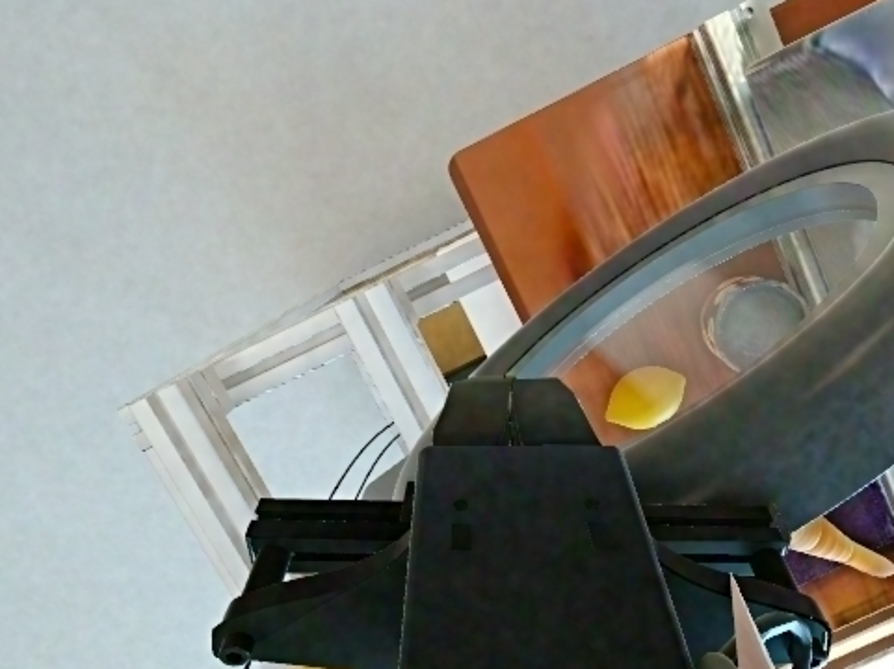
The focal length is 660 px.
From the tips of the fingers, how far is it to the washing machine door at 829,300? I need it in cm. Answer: 8.5 centimeters from the fingertips.
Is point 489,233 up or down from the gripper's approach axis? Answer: You'd move down.
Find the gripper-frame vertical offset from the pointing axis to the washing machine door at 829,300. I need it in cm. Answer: You'd move 2.3 centimeters up.
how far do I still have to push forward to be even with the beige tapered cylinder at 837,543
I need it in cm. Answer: It's 19.9 centimeters.
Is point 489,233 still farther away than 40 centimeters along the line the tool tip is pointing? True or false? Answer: False.
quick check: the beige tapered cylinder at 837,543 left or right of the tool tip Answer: That's right.
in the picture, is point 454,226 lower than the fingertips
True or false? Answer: False.
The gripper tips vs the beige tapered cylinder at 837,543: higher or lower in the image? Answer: In the image, the gripper tips appear higher than the beige tapered cylinder at 837,543.
